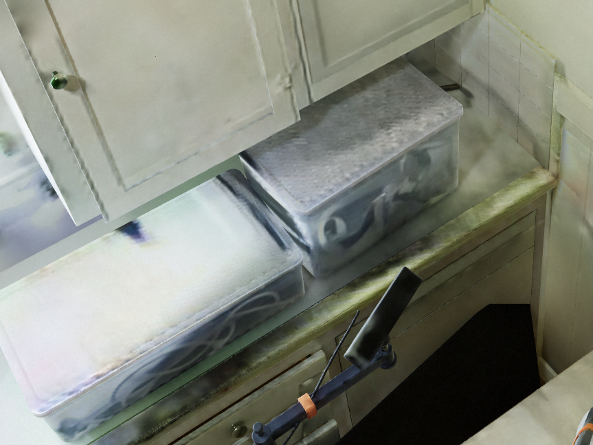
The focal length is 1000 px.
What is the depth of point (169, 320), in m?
1.917
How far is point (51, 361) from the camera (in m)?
1.863
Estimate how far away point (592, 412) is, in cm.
149.2
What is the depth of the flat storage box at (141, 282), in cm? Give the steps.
True size ≈ 57.3 cm
Endpoints: (7, 362), (268, 208)
Size in pixels = sqrt((268 - 7)^2 + (362 - 208)^2) = 303 px
Distance from the camera = focal length * true size / size in pixels = 1000 * 57.3 / 303 = 189.1 cm
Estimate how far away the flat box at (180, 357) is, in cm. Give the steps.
True size ≈ 54.0 cm
Endpoints: (54, 431), (303, 285)
Size in pixels = sqrt((303 - 54)^2 + (431 - 285)^2) = 289 px
Distance from the camera = focal length * true size / size in pixels = 1000 * 54.0 / 289 = 186.9 cm
